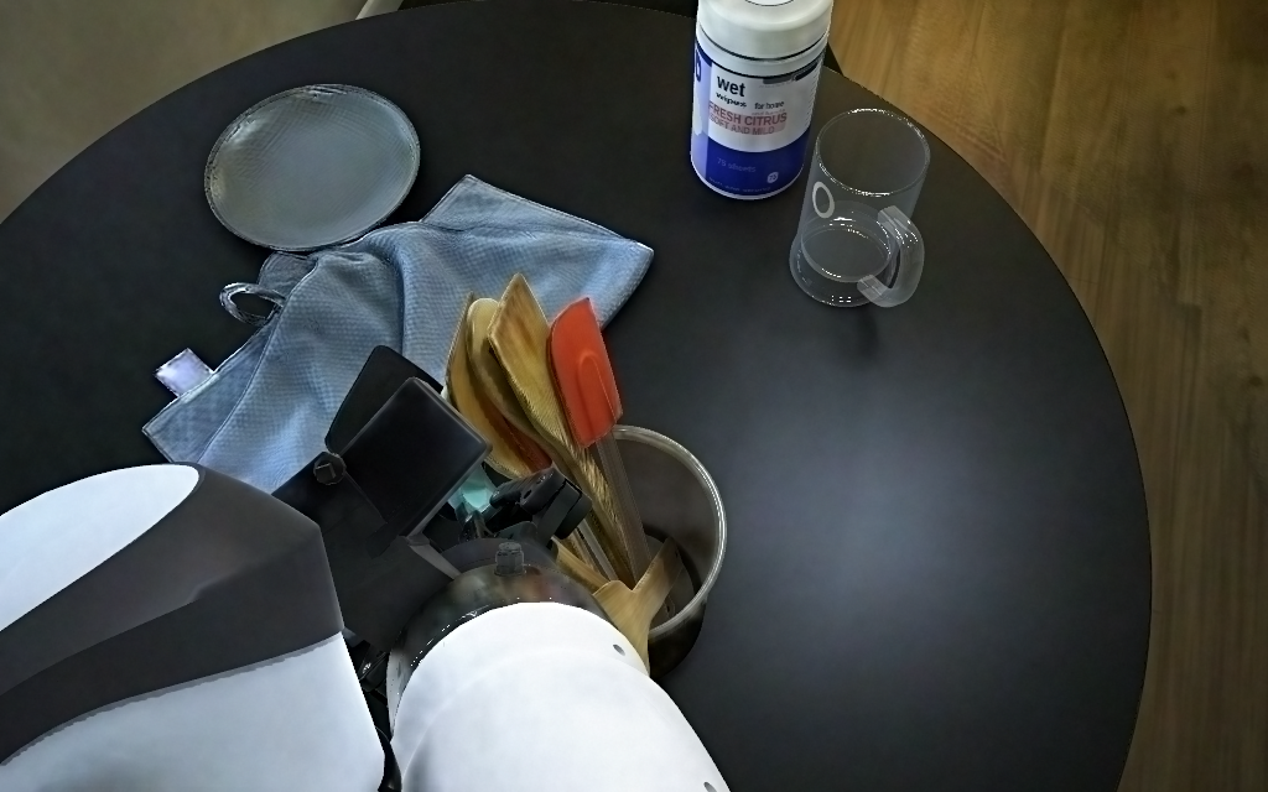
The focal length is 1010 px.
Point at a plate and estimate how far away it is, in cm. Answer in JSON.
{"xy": [356, 171], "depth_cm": 97.0}
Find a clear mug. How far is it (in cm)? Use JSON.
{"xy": [833, 243], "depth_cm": 82.2}
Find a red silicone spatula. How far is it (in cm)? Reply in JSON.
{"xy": [570, 363], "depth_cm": 62.4}
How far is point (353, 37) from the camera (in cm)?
105.9
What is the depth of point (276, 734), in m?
0.228
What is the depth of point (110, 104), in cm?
144.4
